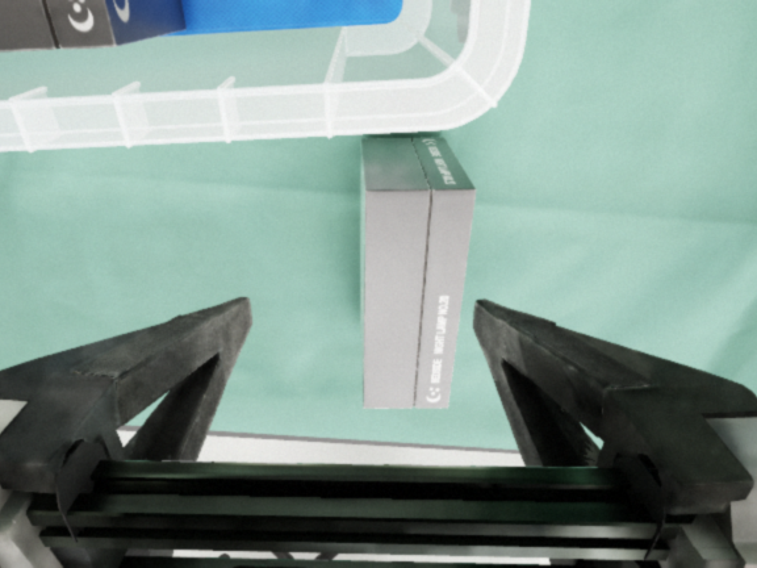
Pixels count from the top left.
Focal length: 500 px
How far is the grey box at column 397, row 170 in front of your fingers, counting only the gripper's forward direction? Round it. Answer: Around 11 cm to go.
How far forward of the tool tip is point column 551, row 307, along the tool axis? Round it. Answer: It's 17 cm.
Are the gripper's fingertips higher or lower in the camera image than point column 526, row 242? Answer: The gripper's fingertips are lower in the camera image.
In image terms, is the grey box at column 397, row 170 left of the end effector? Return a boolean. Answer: false
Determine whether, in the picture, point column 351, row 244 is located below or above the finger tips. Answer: In the picture, point column 351, row 244 is above the finger tips.
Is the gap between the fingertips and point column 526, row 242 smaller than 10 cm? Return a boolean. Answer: false
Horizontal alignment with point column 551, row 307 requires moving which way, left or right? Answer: Should be right.
